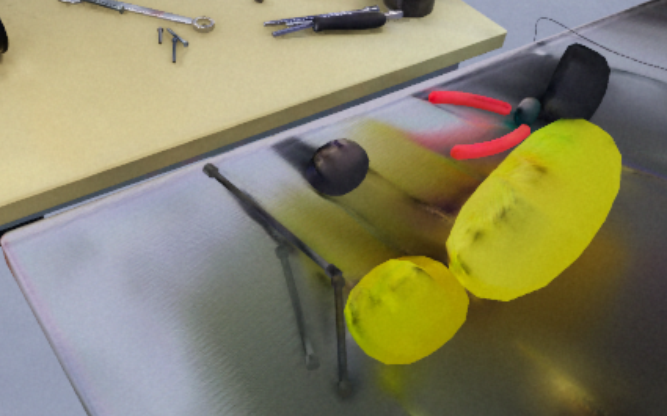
The spot at (462, 223) is how far from the camera (cm)?
59.0cm.
Between the spot at (603, 182) and the spot at (517, 244), which is nearer the lens?
The spot at (517, 244).
What distance separates the spot at (473, 261) from the camera (cm)?
56.6cm.
Estimate depth: the spot at (283, 258). (in cm)
57.8cm.
Report the depth value at the spot at (29, 43). (in cm)
85.5cm.
Quick one: depth of the spot at (182, 107) (cm)?
80.3cm.
